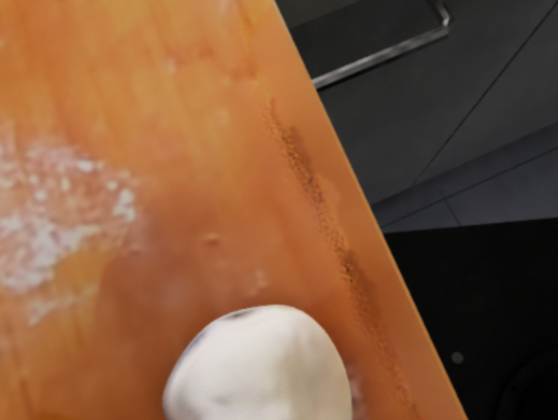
Please tell me whether point <465, 372> or point <72, 347> is farther from the camera.
Answer:
Point <465, 372>.
is point <245, 238> behind point <334, 413> depth-wise
Return a boolean.
Answer:
True
what is distance of point <418, 93> to the camera
Answer in centimeters.
Answer:
59.7 cm.
How far does the camera sit from point <308, 253> (centimeters)?
Answer:
23.1 cm.
